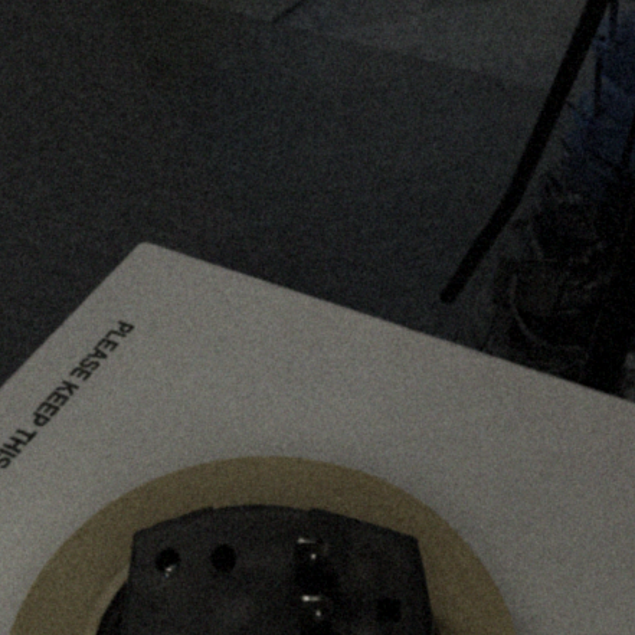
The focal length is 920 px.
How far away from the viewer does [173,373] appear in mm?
296

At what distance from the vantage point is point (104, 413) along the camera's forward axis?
28.3cm

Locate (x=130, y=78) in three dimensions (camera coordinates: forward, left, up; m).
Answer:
(1.925, 0.374, 0.467)

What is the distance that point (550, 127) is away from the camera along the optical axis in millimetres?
554

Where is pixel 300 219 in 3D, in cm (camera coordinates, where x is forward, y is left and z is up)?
(159.0, 2.9, 15.8)

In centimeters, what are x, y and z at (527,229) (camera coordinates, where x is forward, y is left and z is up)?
(153.1, -33.8, 13.5)

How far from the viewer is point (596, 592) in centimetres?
23.8

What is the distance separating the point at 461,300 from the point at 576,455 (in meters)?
1.182

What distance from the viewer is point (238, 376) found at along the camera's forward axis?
0.970ft

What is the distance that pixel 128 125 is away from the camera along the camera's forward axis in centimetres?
179.7

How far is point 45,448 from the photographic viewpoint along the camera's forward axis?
272 millimetres

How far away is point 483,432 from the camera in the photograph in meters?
0.279

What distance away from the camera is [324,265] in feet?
4.928

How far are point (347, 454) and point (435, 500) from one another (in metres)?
0.030
